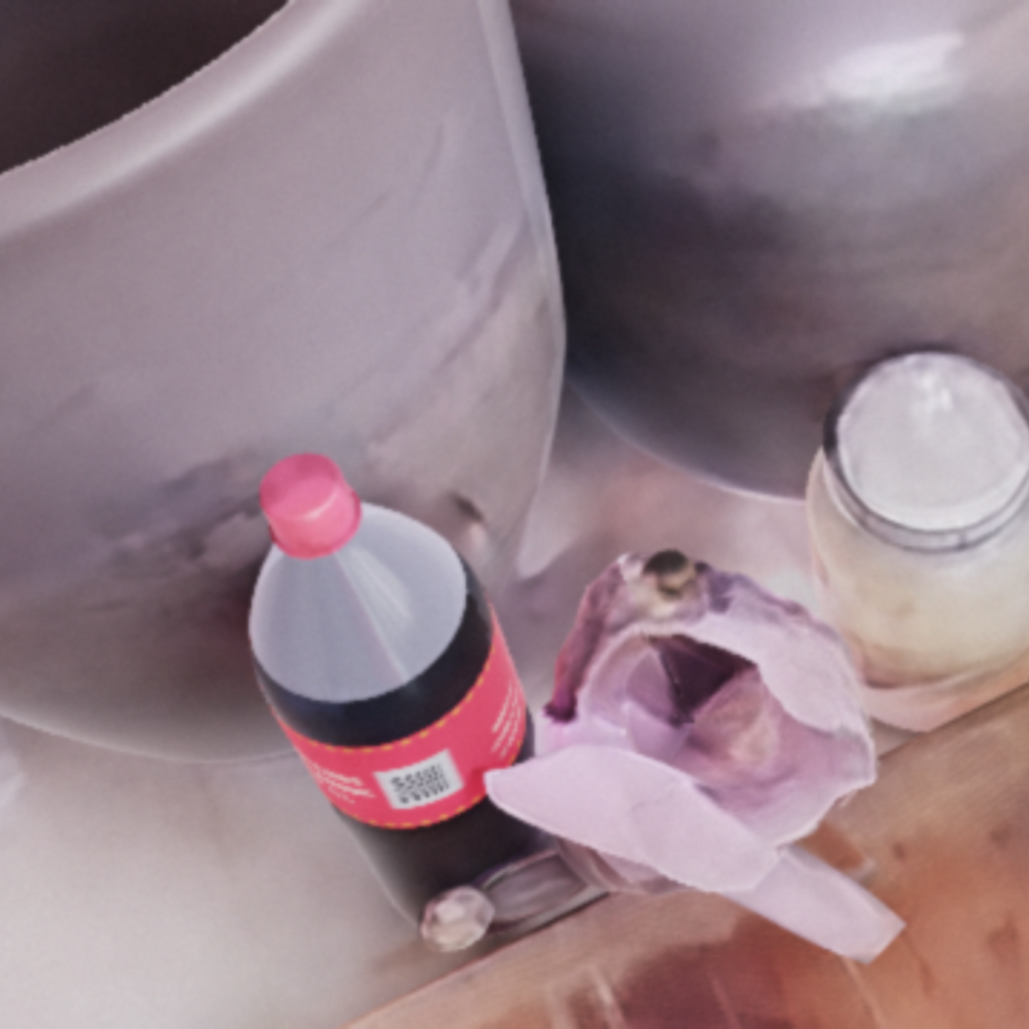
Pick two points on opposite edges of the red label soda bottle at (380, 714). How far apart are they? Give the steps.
Actual size ~ 10.0 cm
Edge pixels: (303, 759), (505, 644)
Apparent size = sqrt((505 - 303)**2 + (759 - 644)**2) = 232 px
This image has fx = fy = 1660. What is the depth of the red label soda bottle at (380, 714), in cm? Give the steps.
Distance from the camera = focal length * actual size / apparent size = 1660 * 10.0 / 232 = 71.6 cm
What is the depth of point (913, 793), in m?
0.82
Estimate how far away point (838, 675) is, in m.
0.76
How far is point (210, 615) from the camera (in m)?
0.73
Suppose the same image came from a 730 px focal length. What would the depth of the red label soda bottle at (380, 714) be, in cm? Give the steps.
Distance from the camera = focal length * actual size / apparent size = 730 * 10.0 / 232 = 31.5 cm
